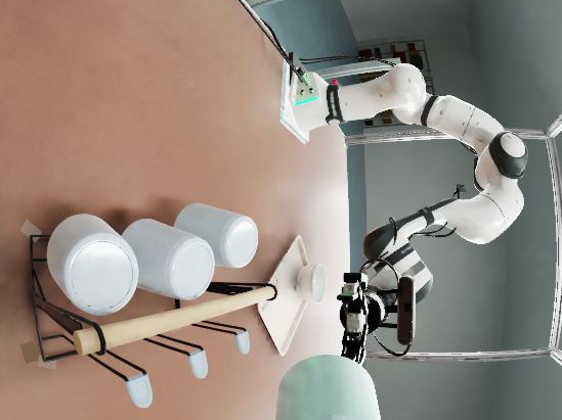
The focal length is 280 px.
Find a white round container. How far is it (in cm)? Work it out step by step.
Position in the image: (314, 292)
Edge pixels: (311, 263), (311, 303)
Size in the image = 303 - 263 = 40 px
Actual size ≈ 11.4 cm
Depth = focal length · actual size / size in the image = 280 · 11.4 / 40 = 79.8 cm
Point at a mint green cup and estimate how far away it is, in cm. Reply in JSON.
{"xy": [342, 414], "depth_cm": 12.0}
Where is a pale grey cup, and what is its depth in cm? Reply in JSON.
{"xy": [98, 281], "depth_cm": 14.4}
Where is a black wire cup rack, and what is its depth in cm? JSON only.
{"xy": [122, 334], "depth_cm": 13.7}
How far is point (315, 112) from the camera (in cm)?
77.2
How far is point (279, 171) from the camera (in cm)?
74.1
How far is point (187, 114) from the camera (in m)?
0.412
